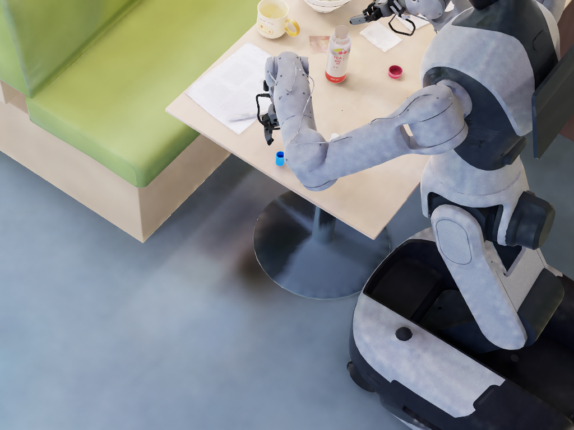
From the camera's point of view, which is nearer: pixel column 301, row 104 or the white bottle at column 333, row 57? pixel column 301, row 104
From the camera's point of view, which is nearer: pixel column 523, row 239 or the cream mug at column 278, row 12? pixel column 523, row 239
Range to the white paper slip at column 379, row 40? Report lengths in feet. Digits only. 9.8
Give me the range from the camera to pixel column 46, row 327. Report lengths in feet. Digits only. 10.4
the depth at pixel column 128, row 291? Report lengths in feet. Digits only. 10.8
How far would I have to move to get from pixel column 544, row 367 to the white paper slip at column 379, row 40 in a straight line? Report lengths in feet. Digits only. 3.6
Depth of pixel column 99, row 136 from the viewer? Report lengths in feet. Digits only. 10.1
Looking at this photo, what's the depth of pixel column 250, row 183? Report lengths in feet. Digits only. 11.7
